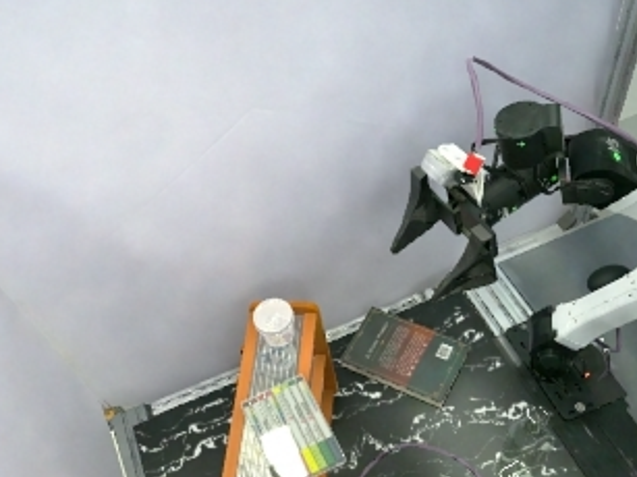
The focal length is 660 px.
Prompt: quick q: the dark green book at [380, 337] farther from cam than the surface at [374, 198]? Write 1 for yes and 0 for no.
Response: 1

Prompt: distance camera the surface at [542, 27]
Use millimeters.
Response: 999 millimeters

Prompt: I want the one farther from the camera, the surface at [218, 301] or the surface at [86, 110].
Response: the surface at [218, 301]

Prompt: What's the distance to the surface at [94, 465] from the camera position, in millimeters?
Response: 1031 millimeters

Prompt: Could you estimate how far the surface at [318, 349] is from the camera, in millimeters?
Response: 1105 millimeters

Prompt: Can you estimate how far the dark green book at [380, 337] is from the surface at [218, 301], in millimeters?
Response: 343 millimeters

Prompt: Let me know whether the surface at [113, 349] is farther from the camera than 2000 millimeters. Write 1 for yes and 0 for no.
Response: 0

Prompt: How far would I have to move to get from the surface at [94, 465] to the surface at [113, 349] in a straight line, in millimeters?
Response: 209 millimeters

